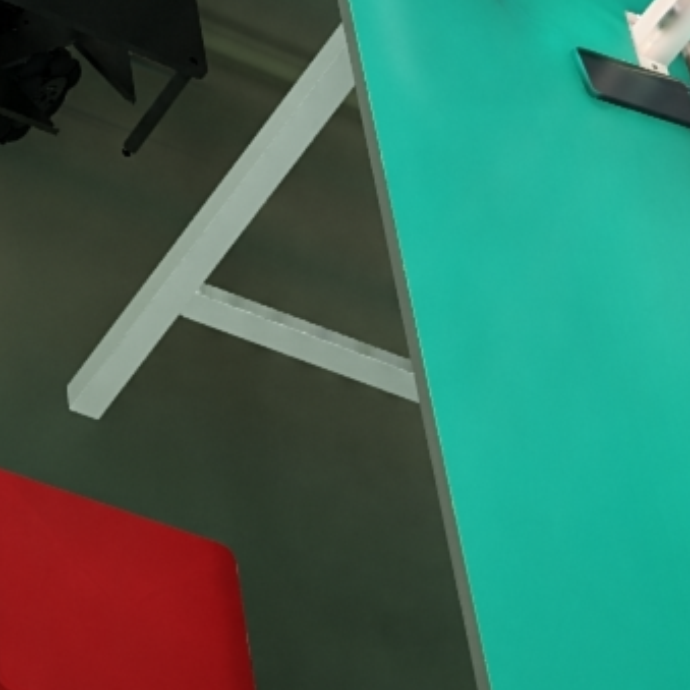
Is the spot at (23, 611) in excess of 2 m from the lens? yes
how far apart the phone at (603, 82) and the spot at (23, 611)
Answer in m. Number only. 1.02
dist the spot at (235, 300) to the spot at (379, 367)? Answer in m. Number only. 0.20
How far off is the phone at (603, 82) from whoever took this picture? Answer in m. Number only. 4.25
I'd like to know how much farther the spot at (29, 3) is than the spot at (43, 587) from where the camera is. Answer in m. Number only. 1.00
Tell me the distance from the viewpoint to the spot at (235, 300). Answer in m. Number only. 4.57
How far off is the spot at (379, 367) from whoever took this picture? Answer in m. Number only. 4.66
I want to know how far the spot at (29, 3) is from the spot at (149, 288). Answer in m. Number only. 0.38
